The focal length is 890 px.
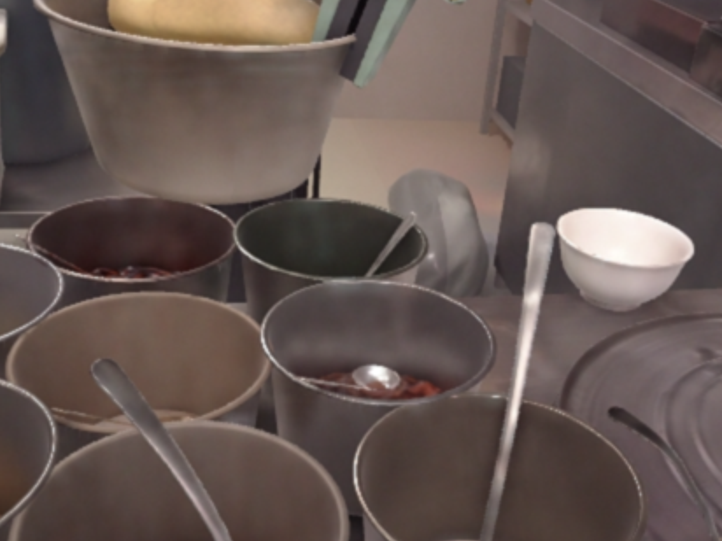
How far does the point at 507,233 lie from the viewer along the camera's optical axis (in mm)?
2354

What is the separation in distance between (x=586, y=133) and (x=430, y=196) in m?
0.603

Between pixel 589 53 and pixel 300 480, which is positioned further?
pixel 589 53

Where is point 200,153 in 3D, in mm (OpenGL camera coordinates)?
(-69, 51, -394)

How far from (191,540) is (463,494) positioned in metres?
0.146

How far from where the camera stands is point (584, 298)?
2.516 ft

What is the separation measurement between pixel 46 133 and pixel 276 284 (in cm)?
118.4

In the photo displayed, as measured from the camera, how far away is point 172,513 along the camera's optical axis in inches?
17.27

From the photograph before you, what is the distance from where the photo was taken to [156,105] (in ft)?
1.247

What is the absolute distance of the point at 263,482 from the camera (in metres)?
0.428

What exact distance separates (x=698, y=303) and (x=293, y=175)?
487mm

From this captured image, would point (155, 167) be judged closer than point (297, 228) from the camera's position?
Yes

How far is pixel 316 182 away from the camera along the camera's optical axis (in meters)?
1.263

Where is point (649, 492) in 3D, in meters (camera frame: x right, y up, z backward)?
(0.167, -0.129, -0.502)

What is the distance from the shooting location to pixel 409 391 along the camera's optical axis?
56.3 cm

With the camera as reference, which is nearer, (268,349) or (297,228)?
(268,349)

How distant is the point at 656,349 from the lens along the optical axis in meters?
0.648
